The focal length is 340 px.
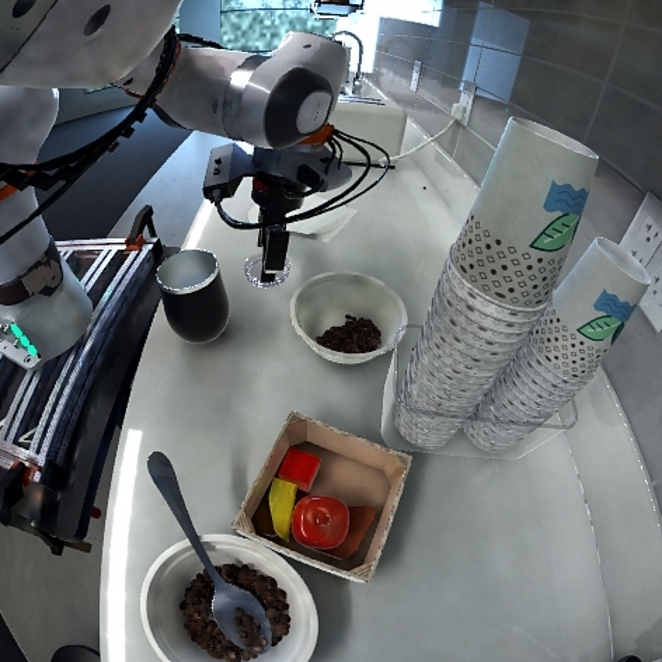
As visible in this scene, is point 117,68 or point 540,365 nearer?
point 117,68

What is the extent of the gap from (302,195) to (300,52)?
0.162m

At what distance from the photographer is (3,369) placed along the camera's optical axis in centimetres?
40.4

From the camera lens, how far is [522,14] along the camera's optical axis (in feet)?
1.174

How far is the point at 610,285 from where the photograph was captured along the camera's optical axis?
194mm

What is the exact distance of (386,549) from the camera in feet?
0.971

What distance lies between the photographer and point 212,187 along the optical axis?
0.338m

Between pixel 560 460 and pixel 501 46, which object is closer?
pixel 560 460

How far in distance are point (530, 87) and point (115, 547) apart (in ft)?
2.883

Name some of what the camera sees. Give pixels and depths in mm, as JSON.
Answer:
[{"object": "black tumbler", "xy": [185, 299], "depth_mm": 367}, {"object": "silver spoon", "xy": [157, 464], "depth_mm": 250}, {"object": "white bowl", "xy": [296, 645], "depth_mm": 200}]

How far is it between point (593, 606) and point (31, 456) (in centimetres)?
74.5

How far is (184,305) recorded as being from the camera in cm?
37.3

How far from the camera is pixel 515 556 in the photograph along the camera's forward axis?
28.5 cm

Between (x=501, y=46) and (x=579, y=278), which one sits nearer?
(x=579, y=278)

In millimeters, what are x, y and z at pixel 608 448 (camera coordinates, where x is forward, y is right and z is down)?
(304, 341, 143)

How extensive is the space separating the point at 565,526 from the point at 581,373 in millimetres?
226

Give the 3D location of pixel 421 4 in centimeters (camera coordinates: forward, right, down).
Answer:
(76.6, 30.7, -113.6)

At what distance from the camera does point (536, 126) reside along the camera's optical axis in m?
0.171
